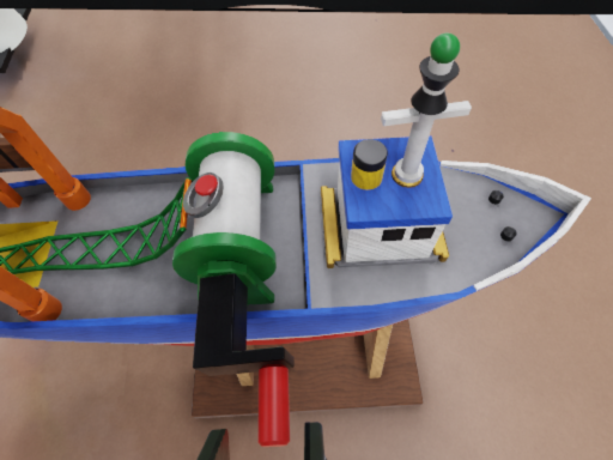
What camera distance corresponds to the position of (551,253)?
0.484 metres

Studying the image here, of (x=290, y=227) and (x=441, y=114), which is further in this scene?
(x=290, y=227)

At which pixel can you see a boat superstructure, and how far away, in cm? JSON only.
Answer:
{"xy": [366, 177], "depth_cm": 21.2}

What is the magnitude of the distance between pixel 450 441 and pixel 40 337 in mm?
353

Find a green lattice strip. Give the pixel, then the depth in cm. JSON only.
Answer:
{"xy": [181, 207], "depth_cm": 24.6}

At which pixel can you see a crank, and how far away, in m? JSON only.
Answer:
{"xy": [210, 353], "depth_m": 0.196}

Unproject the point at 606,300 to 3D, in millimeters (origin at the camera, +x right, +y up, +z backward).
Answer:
(327, -76, -453)

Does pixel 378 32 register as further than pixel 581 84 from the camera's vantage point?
Yes

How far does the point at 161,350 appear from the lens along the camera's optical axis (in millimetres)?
439

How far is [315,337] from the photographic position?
291mm

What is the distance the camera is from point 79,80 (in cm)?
66.1

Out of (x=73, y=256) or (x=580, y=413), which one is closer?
(x=73, y=256)

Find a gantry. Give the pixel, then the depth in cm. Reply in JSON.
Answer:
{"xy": [40, 150], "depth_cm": 25.2}

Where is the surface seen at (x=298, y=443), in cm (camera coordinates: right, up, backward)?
(-0.7, -20.1, -39.1)

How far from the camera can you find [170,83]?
25.66 inches

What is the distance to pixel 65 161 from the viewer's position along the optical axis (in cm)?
57.7

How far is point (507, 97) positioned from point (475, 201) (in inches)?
16.65

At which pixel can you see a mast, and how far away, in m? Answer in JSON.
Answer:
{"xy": [430, 109], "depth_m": 0.176}

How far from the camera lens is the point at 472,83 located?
63.2 cm

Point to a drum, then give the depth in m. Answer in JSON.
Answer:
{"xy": [234, 221], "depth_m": 0.224}

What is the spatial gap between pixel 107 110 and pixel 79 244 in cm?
41.8

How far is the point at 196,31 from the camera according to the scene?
2.352 feet

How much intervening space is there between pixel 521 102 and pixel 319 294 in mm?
525
